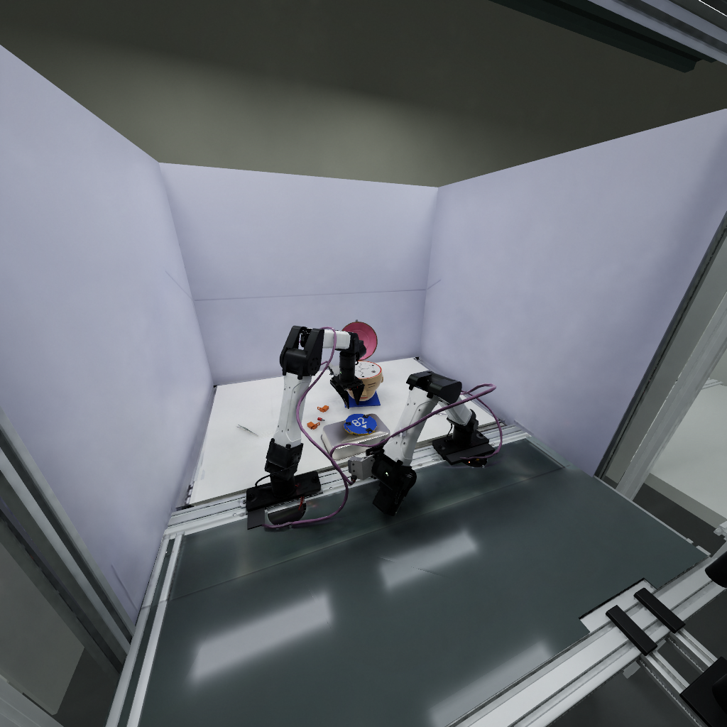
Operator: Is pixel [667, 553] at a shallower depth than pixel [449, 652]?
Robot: no
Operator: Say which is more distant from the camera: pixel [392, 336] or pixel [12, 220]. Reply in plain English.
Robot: The farther one is pixel [392, 336].
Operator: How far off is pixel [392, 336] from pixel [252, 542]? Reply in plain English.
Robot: Around 1.22 m.
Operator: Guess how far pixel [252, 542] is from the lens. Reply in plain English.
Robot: Estimated at 0.65 m.
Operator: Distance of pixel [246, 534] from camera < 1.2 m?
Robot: yes
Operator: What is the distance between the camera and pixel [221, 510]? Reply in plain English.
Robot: About 0.73 m from the camera.
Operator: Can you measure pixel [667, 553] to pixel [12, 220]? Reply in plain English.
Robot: The distance is about 1.38 m.
